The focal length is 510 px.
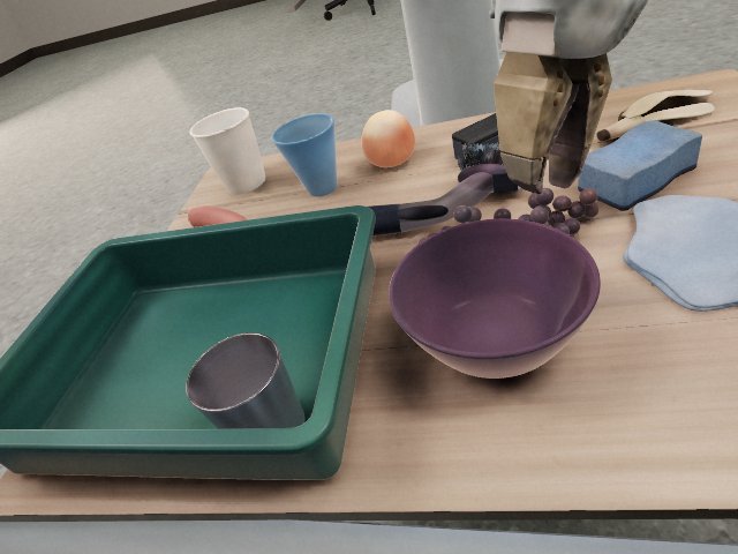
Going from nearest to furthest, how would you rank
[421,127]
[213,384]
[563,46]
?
[563,46] → [213,384] → [421,127]

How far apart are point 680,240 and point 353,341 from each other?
31.0cm

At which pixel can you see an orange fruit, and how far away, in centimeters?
(389, 132), 67.0 centimeters

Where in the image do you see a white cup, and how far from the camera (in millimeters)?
(221,144), 697 millimeters

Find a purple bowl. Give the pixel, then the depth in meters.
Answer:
(473, 302), 0.459 meters

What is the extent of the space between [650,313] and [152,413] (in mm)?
439

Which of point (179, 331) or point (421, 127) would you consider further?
point (421, 127)

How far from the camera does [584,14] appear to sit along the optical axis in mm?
298

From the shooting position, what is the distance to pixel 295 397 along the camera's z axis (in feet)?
1.284

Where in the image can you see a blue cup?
(314, 151)

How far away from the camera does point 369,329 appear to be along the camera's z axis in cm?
47.9

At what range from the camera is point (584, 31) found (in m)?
0.304

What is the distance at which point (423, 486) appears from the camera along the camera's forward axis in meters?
0.351

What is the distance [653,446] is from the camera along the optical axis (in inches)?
13.15

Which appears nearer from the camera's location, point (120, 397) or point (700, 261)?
point (700, 261)

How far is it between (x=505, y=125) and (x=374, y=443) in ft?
0.833

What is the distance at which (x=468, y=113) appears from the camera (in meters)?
0.998

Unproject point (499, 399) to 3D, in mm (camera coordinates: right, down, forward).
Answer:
(100, 94, 388)

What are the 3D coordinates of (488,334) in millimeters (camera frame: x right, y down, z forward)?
(101, 49, 430)

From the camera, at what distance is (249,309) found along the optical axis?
54.0 centimetres

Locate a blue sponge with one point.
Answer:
(611, 169)

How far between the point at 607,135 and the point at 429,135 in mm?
249
